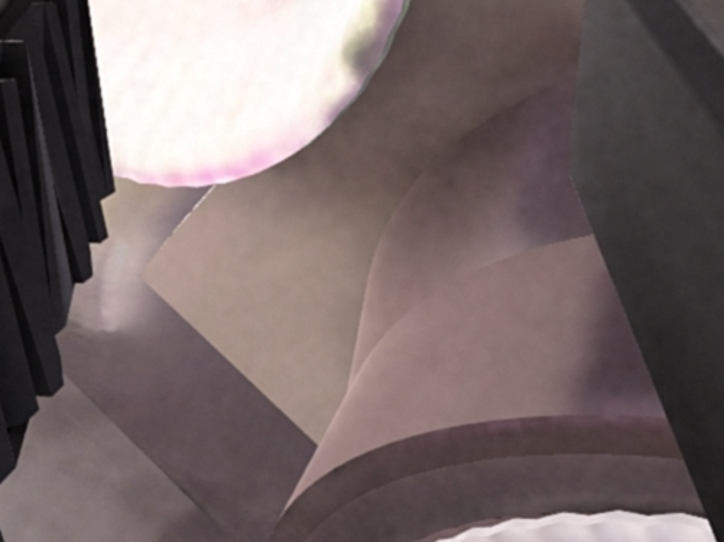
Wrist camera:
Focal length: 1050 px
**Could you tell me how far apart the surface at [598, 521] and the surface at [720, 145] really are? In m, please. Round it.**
0.11m.

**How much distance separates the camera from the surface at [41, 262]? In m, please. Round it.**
0.07m.

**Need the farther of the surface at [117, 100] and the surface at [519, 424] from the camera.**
The surface at [117, 100].

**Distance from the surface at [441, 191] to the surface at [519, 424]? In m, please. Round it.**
0.08m.

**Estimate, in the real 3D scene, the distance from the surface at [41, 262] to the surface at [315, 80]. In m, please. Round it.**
0.13m.

